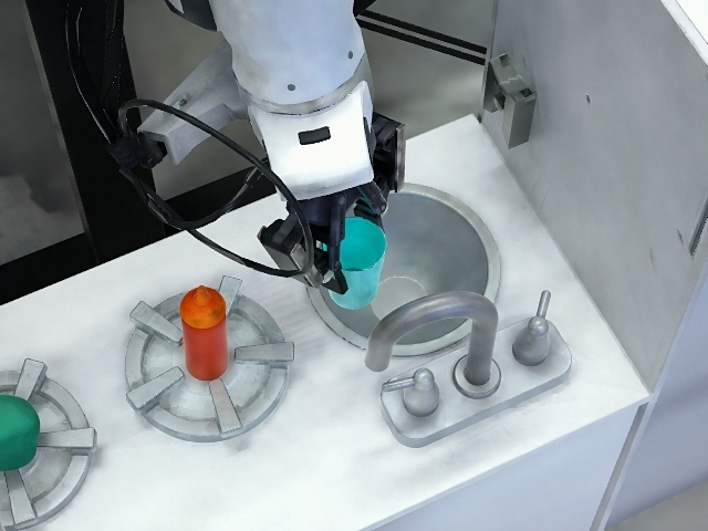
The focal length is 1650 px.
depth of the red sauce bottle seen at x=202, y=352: 1.27 m.
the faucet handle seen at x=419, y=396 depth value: 1.27 m.
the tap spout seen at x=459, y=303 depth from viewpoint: 1.18 m.
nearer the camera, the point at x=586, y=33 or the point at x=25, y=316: The point at x=586, y=33.
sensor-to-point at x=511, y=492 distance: 1.40 m.
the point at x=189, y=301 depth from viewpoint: 1.24 m.
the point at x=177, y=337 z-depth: 1.32 m.
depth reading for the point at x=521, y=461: 1.34 m.
